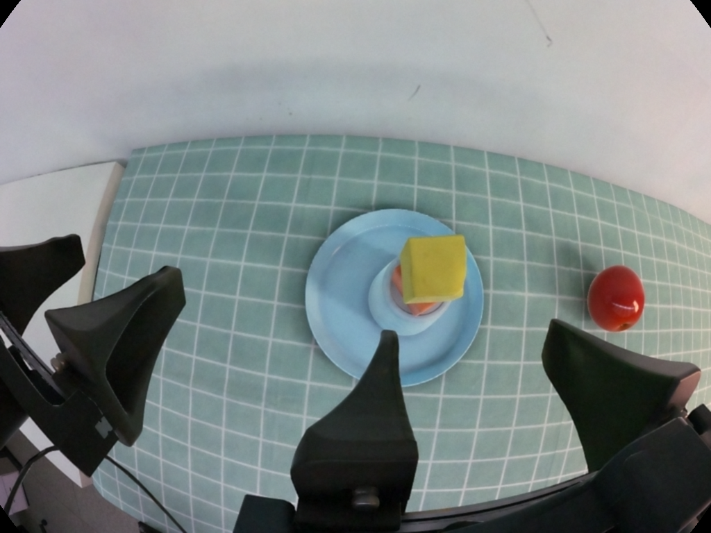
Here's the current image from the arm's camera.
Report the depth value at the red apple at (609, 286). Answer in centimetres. Roughly 24.2 centimetres from the viewpoint.
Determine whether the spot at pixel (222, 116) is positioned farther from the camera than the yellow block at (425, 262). yes
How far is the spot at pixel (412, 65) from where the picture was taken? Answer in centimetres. Depth: 23.1 centimetres.
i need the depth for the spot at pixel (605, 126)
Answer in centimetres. Depth: 23.2 centimetres.
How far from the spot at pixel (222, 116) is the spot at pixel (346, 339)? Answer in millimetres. It's about 312 millimetres.
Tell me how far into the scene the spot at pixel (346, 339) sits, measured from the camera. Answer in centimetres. The spot at pixel (346, 339) sits about 29.3 centimetres away.
